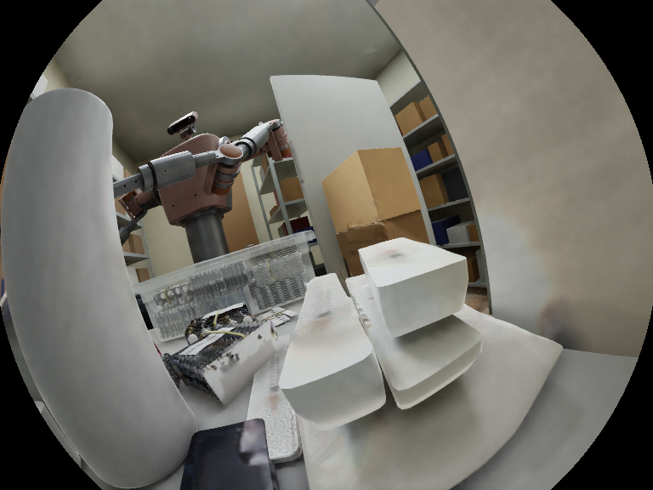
Estimate the camera's range to the tall white cylinder at pixel (70, 217).
(A) 27.2 centimeters (B) 12.7 centimeters (C) 5.9 centimeters
(C) 5.9 centimeters

Compared with the surface at (273, 162), is the stacked carton at pixel (362, 173) closer to the camera?
(A) Yes (B) No
(A) Yes

Give the depth of the long white block at pixel (330, 327) relative to the camera.
(A) 8.4 centimeters (B) 2.0 centimeters (C) 1.0 centimeters (D) 4.1 centimeters
(A) 8.4 centimeters

How far does the surface at (577, 221) lie from the point of view of this shot?
(A) 1.4 centimeters (B) 7.2 centimeters (C) 2.4 centimeters (D) 4.1 centimeters
(B) 7.2 centimeters

Depth of the surface at (299, 353) from the viewer?
(A) 1.8 centimeters (B) 7.0 centimeters (C) 13.9 centimeters (D) 3.6 centimeters
(B) 7.0 centimeters

depth of the surface at (354, 444)
(A) 14.6 centimeters (B) 6.4 centimeters (C) 9.7 centimeters (D) 4.3 centimeters
(B) 6.4 centimeters

